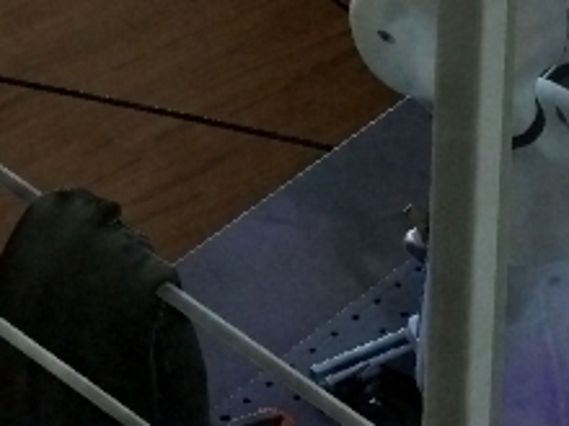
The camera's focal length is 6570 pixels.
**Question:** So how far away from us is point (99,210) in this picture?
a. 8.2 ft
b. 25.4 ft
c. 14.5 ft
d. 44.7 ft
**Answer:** c.

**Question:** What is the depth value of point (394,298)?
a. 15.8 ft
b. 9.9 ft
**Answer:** a.

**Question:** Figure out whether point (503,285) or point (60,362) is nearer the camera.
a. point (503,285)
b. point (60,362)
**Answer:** a.

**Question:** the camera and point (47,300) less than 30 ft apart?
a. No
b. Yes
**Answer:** b.

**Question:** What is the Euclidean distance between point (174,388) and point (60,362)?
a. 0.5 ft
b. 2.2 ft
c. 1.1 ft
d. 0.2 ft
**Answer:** a.

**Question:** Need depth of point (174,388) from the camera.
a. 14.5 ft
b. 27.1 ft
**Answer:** a.

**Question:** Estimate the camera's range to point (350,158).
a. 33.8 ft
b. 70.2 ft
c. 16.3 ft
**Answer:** c.

